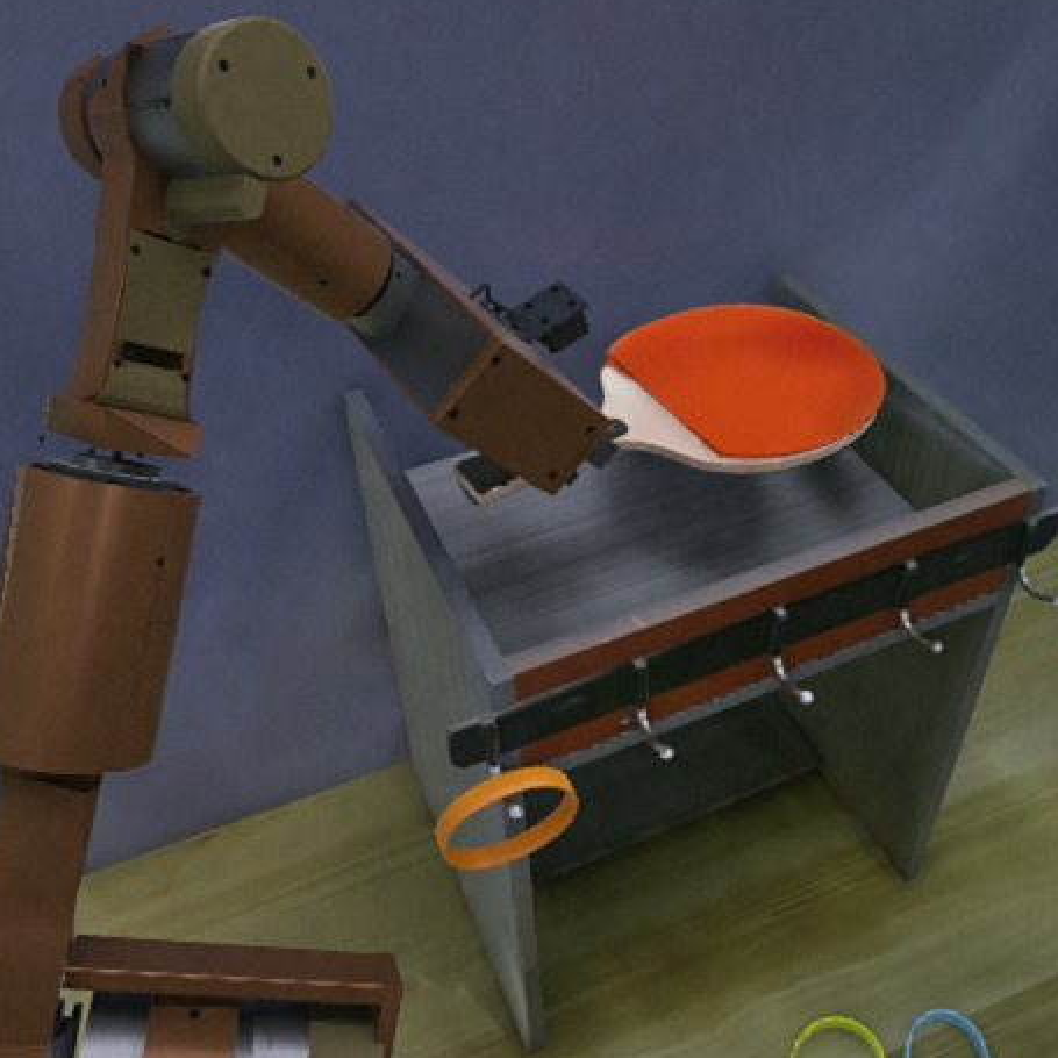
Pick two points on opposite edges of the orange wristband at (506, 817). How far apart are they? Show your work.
True size ~ 6.9 cm
Endpoints: (442, 850), (571, 785)
Apparent size = sqrt((571 - 442)**2 + (850 - 785)**2) = 144 px
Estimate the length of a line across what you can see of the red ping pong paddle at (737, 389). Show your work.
True size ~ 16.1 cm
Endpoints: (602, 389), (885, 389)
Apparent size = 885 - 602 = 283 px
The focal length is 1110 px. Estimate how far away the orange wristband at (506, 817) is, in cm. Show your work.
Depth = focal length * true size / apparent size = 1110 * 6.9 / 144 = 53.2 cm
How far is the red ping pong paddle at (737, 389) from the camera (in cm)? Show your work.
Depth = focal length * true size / apparent size = 1110 * 16.1 / 283 = 63.1 cm
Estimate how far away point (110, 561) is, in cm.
34.8
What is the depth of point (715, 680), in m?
0.579
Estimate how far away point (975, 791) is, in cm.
91.0
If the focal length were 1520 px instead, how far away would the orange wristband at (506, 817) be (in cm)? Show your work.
Depth = focal length * true size / apparent size = 1520 * 6.9 / 144 = 72.8 cm
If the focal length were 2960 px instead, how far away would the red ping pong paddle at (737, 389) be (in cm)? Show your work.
Depth = focal length * true size / apparent size = 2960 * 16.1 / 283 = 168.4 cm
